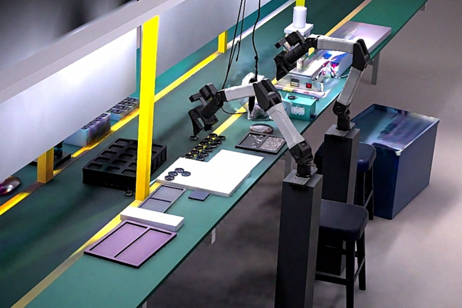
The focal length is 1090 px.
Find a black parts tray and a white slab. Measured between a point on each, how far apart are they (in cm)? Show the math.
Black parts tray: pixel (242, 143), depth ≈ 506.5 cm
White slab: pixel (219, 175), depth ≈ 467.7 cm
Offset in the image plane ≈ 17.1 cm
Depth offset = 506.5 − 467.7 = 38.8 cm
Distance = √(offset in the image plane² + depth offset²) = √(17.1² + 38.8²) = 42.4 cm
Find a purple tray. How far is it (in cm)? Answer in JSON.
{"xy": [119, 242], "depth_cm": 410.4}
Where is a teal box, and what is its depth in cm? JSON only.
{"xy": [304, 106], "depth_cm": 534.6}
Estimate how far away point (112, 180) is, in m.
4.536
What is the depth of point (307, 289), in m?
4.901
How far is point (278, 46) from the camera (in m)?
5.196
